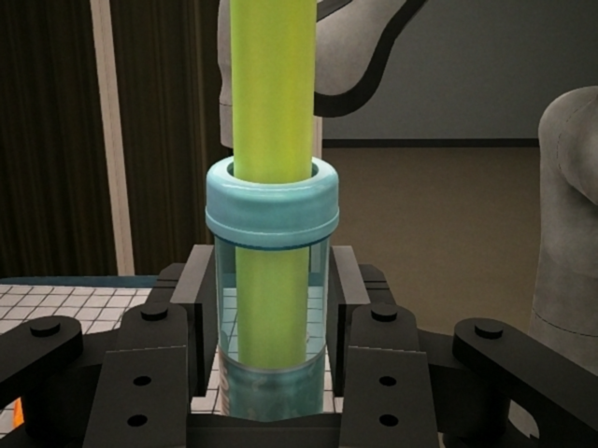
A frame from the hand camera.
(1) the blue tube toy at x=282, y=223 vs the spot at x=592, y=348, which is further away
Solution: the spot at x=592, y=348
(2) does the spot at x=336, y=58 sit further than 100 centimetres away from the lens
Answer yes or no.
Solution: no
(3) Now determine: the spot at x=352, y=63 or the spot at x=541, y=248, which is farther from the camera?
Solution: the spot at x=541, y=248
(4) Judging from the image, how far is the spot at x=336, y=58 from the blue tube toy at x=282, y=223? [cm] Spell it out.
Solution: forty-three centimetres
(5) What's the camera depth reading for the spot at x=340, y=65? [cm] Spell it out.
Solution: fifty-three centimetres
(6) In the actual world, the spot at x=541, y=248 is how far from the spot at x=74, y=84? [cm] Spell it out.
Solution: one hundred one centimetres
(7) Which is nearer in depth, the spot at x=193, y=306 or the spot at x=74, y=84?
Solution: the spot at x=193, y=306
